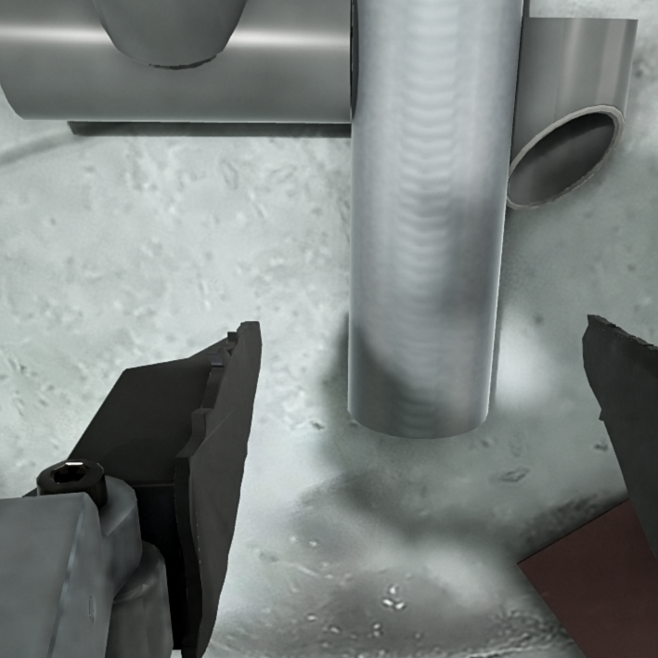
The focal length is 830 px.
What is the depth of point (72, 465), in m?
0.069
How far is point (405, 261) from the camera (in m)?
0.154
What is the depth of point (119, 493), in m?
0.070
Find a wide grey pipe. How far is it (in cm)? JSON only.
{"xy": [415, 185], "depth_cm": 14.8}
